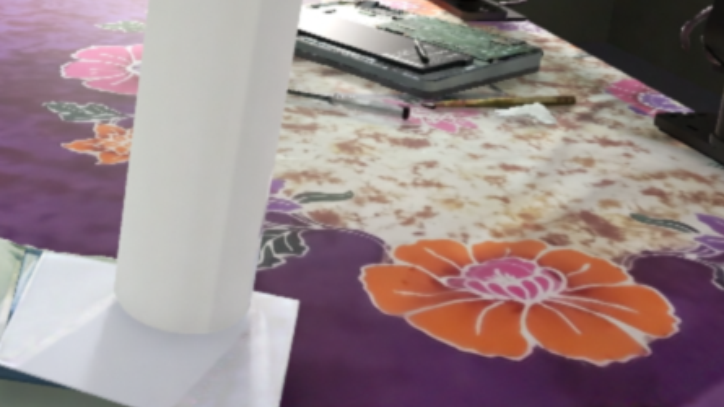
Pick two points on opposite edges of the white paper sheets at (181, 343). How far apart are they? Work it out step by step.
Actual size ≈ 14.7 cm
Edges: (22, 294), (284, 376)
Size in the image = √((284 − 22)² + (376 − 294)²) = 275 px
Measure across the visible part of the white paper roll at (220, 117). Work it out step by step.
Actual size ≈ 7.4 cm
Edges: (135, 107), (281, 125)
Size in the image = √((281 − 135)² + (125 − 107)²) = 147 px
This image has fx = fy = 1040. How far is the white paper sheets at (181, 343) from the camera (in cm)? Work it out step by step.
Depth = focal length × actual size / size in the image = 1040 × 14.7 / 275 = 55.6 cm
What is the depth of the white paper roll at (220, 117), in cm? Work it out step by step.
Depth = focal length × actual size / size in the image = 1040 × 7.4 / 147 = 52.4 cm
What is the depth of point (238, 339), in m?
0.54
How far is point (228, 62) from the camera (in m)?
0.49
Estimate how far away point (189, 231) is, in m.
0.52
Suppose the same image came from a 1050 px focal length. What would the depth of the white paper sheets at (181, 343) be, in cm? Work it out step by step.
Depth = focal length × actual size / size in the image = 1050 × 14.7 / 275 = 56.1 cm
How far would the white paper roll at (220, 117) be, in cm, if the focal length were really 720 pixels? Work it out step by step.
Depth = focal length × actual size / size in the image = 720 × 7.4 / 147 = 36.2 cm
